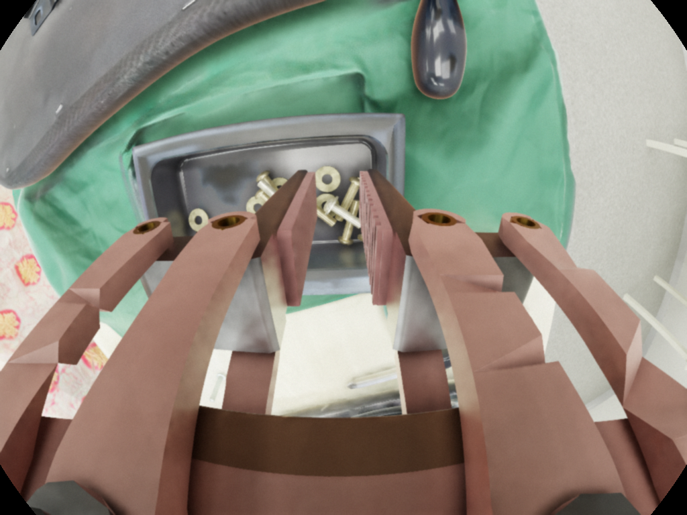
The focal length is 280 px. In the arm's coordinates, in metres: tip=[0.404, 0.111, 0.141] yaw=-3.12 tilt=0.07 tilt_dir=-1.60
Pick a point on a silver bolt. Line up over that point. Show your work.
Silver bolt: pixel (342, 213)
Spot straight below the gripper: (338, 169)
Offset right in the picture ≈ 0.002 m
Offset up in the picture ≈ -0.027 m
Picture right, in the arm's axes = (cos(yaw), sin(yaw)) = (cos(-3.12), sin(-3.12)) = (-1.000, -0.022)
Picture up, in the arm's axes = (-sin(yaw), cos(yaw)) = (0.022, -1.000)
Move = offset right * picture right + offset up * picture up = 0.002 * (-1.000, -0.022) + (-0.027) * (0.022, -1.000) = (-0.003, 0.027) m
Target = tip + move = (0.404, 0.111) + (-0.003, 0.027) = (0.401, 0.138) m
Length of the move = sqrt((-0.003)^2 + 0.027^2) = 0.027 m
Lined up to begin with (within 0.02 m)? 0.027 >= 0.02, so no
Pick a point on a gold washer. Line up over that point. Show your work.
Gold washer: pixel (329, 188)
Spot straight below the gripper: (338, 169)
Offset right in the picture ≈ -0.005 m
Offset up in the picture ≈ -0.013 m
Picture right, in the arm's axes = (cos(yaw), sin(yaw)) = (cos(-3.12), sin(-3.12)) = (-1.000, -0.022)
Picture up, in the arm's axes = (-sin(yaw), cos(yaw)) = (0.022, -1.000)
Move = offset right * picture right + offset up * picture up = -0.005 * (-1.000, -0.022) + (-0.013) * (0.022, -1.000) = (0.005, 0.013) m
Target = tip + move = (0.404, 0.111) + (0.005, 0.013) = (0.409, 0.124) m
Length of the move = sqrt(0.005^2 + 0.013^2) = 0.014 m
Lined up to begin with (within 0.02 m)? 0.014 < 0.02, so yes
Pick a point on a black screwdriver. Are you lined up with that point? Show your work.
Black screwdriver: pixel (431, 43)
Spot straight below the gripper: (338, 169)
Offset right in the picture ≈ 0.052 m
Offset up in the picture ≈ 0.080 m
Picture right, in the arm's axes = (cos(yaw), sin(yaw)) = (cos(-3.12), sin(-3.12)) = (-1.000, -0.022)
Picture up, in the arm's axes = (-sin(yaw), cos(yaw)) = (0.022, -1.000)
Move = offset right * picture right + offset up * picture up = 0.052 * (-1.000, -0.022) + 0.080 * (0.022, -1.000) = (-0.050, -0.081) m
Target = tip + move = (0.404, 0.111) + (-0.050, -0.081) = (0.354, 0.030) m
Length of the move = sqrt((-0.050)^2 + (-0.081)^2) = 0.095 m
Lined up (within 0.02 m)? 0.095 >= 0.02, so no
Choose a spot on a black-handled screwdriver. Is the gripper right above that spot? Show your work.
Black-handled screwdriver: pixel (391, 373)
Spot straight below the gripper: (338, 169)
Offset right in the picture ≈ 0.050 m
Offset up in the picture ≈ -0.189 m
Picture right, in the arm's axes = (cos(yaw), sin(yaw)) = (cos(-3.12), sin(-3.12)) = (-1.000, -0.022)
Picture up, in the arm's axes = (-sin(yaw), cos(yaw)) = (0.022, -1.000)
Move = offset right * picture right + offset up * picture up = 0.050 * (-1.000, -0.022) + (-0.189) * (0.022, -1.000) = (-0.054, 0.188) m
Target = tip + move = (0.404, 0.111) + (-0.054, 0.188) = (0.350, 0.299) m
Length of the move = sqrt((-0.054)^2 + 0.188^2) = 0.196 m
Lined up (within 0.02 m)? 0.196 >= 0.02, so no
